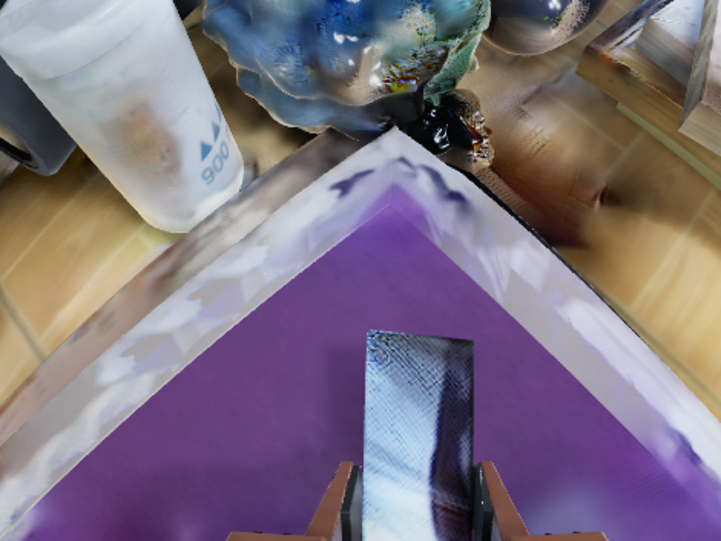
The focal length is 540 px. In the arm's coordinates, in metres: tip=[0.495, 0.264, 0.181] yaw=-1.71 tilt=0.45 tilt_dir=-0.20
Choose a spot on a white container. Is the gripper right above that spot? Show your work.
White container: pixel (143, 94)
Going straight down, the gripper lands at: (411, 489)
Error right in the image ≈ -0.136 m
Error up in the image ≈ 0.183 m
Image right, in the arm's axes = (cos(yaw), sin(yaw)) = (cos(-1.71), sin(-1.71)) = (-0.139, -0.990)
Image up, in the arm's axes = (-sin(yaw), cos(yaw)) = (0.990, -0.139)
Move = error right × image right + error up × image up = -0.136 × (-0.139, -0.990) + 0.183 × (0.990, -0.139) = (0.200, 0.109) m
Target = tip + move = (0.495, 0.264) + (0.200, 0.109) = (0.695, 0.373) m
Distance to move = √(0.200² + 0.109²) = 0.228 m
Lined up (within 0.02 m)? 0.228 ≥ 0.02, so no
